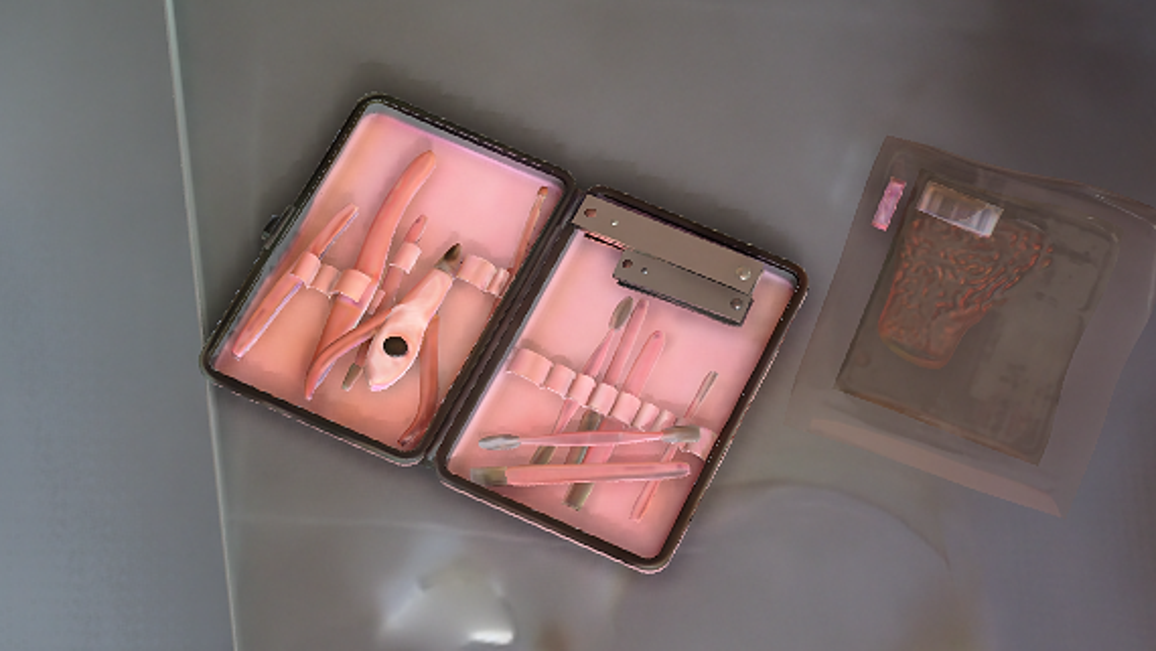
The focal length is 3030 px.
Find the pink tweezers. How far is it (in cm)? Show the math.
Location: (276, 293)
Edge pixels: (231, 355), (295, 275)
Size in pixels = sqrt((295 - 231)^2 + (355 - 275)^2) = 102 px
Physical size: about 4.4 cm
Distance from the camera = focal length * physical size / size in pixels = 3030 * 4.4 / 102 = 130.7 cm
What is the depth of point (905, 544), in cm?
118.2
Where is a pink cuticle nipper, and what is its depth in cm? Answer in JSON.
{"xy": [406, 339], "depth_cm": 121.4}
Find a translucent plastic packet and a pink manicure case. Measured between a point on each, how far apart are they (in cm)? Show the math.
Translucent plastic packet: at (1017, 368), depth: about 121.7 cm
Pink manicure case: at (538, 359), depth: about 121.3 cm
Gap across the image: about 19.2 cm
Depth gap = 121.7 - 121.3 = 0.4 cm
Straight-line distance = sqrt(gap across the image^2 + depth gap^2) = sqrt(19.2^2 + 0.4^2) = 19.2 cm
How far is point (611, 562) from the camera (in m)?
1.176
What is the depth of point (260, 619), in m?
1.160
